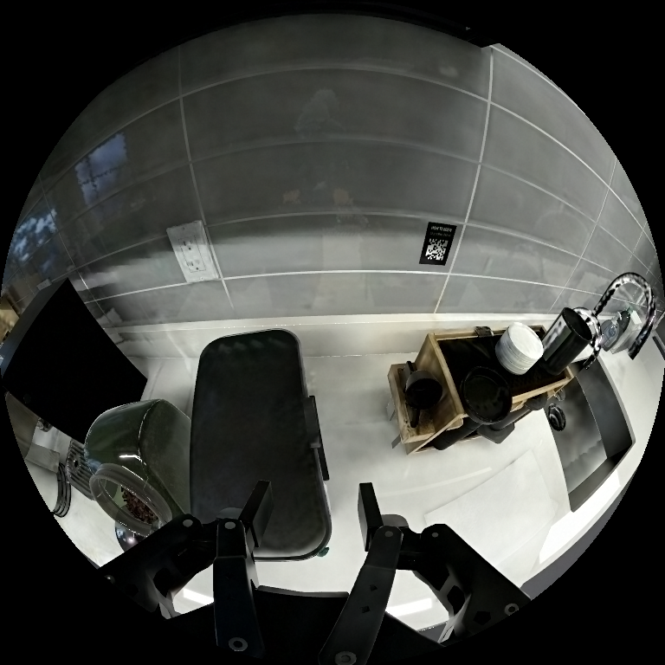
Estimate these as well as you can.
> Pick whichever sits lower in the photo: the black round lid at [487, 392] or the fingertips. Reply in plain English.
In the photo, the fingertips appear lower than the black round lid at [487, 392].
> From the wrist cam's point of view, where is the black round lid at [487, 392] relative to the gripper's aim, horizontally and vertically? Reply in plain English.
Slide 19.1 centimeters to the right and 2.7 centimeters up.
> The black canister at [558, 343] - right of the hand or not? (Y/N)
Y.
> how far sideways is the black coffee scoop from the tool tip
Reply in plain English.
From here, 11.3 centimeters to the right.
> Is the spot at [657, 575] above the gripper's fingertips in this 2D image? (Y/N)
N.
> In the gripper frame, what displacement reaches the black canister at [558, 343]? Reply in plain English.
Using the gripper's own axes, the move from the fingertips to the black canister at [558, 343] is 32.1 centimeters to the right, 8.2 centimeters up and 9.2 centimeters forward.
